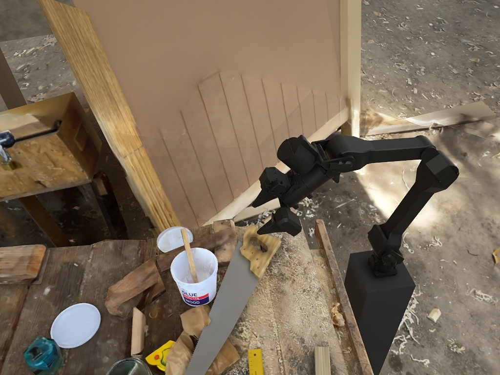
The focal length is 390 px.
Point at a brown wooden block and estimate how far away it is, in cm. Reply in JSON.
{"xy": [136, 295], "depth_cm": 102.2}
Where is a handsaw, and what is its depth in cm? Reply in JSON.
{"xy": [236, 278], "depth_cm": 107.9}
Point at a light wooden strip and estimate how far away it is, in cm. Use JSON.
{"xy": [322, 354], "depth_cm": 92.4}
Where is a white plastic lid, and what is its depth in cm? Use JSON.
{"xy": [86, 318], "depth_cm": 103.8}
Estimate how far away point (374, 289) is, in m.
1.075
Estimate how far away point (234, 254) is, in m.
1.143
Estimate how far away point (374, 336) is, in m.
1.245
